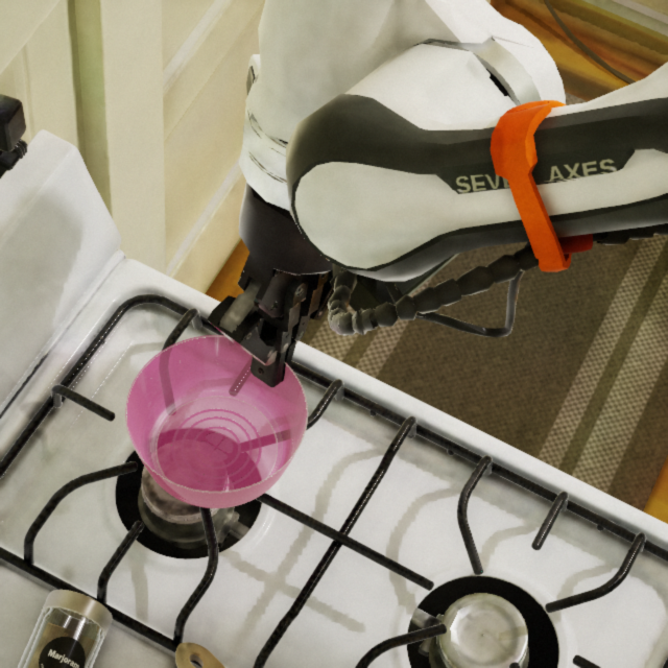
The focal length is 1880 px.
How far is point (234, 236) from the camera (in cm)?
246.7
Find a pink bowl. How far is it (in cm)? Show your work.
Position in the image: (157, 405)
Endpoints: (130, 387), (293, 457)
Span in pixels = √((293 − 130)² + (457 − 387)²) = 177 px
Actual span ≈ 11.8 cm
Depth = focal length × actual span / span in pixels = 1880 × 11.8 / 177 = 125.3 cm
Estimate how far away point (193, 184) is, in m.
2.23
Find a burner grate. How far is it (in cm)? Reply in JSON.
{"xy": [639, 541], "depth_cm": 124.6}
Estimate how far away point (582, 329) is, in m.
2.45
